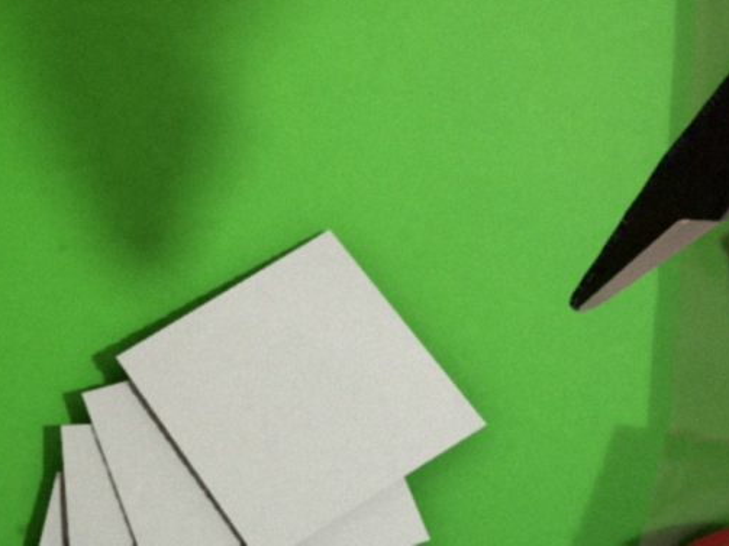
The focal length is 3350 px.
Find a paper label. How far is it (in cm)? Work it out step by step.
Location: (321, 342)
Opposite edges: (188, 461), (407, 324)
Size in pixels = √((407 − 188)² + (461 − 324)²) = 258 px
True size ≈ 4.9 cm
Distance = focal length × true size ÷ size in pixels = 3350 × 4.9 ÷ 258 = 63.6 cm
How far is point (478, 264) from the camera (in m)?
0.621
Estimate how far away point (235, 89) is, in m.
0.639
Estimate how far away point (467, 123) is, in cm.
63.5
